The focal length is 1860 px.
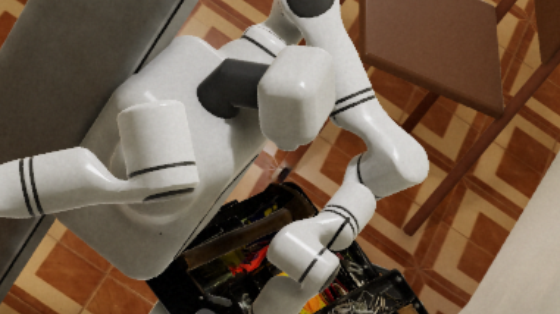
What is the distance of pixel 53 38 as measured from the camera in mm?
2348

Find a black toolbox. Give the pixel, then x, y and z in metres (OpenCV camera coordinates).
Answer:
[410,297], at (0.205, 0.220, 2.910)

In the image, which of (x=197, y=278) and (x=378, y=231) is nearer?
(x=197, y=278)

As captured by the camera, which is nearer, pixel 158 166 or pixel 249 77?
pixel 158 166

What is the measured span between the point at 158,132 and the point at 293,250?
1.000 feet

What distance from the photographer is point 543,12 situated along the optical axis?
13.770 feet

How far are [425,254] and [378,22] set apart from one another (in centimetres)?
62.3

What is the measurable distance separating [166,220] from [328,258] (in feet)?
0.693

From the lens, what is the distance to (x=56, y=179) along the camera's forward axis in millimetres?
2151

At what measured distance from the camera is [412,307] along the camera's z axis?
2.909 m

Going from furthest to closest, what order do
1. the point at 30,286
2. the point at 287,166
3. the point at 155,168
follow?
the point at 287,166 → the point at 30,286 → the point at 155,168

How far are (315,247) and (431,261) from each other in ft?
7.020

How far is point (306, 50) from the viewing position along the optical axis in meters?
2.348

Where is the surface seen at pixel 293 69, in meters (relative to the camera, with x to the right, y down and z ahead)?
(0.016, -0.109, 2.308)

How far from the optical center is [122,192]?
2.154 m

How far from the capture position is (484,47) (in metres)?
4.348

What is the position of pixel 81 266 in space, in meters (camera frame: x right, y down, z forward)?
(-0.417, 0.230, 3.915)

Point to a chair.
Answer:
[425,38]

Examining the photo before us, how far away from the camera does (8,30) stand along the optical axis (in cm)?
428.7
